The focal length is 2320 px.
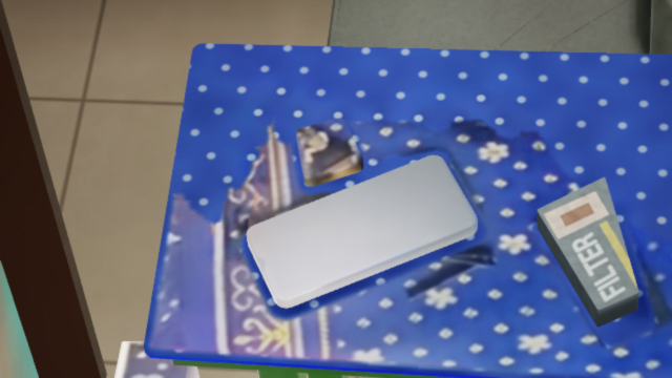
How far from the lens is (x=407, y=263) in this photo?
5.379 ft

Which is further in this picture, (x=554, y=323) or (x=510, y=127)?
(x=510, y=127)

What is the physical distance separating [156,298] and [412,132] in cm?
22.9

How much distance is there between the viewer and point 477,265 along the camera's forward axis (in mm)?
1634

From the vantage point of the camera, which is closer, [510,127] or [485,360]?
[485,360]

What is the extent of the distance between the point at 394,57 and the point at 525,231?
18.9 centimetres

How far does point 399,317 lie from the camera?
1.613m

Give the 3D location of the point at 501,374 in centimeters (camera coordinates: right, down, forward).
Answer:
(11.3, 12.6, 157.9)

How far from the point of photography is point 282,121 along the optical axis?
67.84 inches

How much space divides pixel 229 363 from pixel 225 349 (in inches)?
0.93

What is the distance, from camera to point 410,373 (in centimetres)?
158.7

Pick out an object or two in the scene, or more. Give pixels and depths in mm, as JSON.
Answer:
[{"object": "dark grey filter box", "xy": [602, 252], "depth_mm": 1607}, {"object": "small dark patterned block", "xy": [331, 142], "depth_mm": 1698}, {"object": "silver-grey rounded slab", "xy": [359, 247], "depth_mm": 1638}]

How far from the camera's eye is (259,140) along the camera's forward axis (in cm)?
171.4

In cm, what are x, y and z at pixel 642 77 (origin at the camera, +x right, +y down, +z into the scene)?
(22.8, -8.3, 172.4)

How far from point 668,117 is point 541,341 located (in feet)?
0.711

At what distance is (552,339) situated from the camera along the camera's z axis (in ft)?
5.226

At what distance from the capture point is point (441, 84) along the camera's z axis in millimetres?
1733
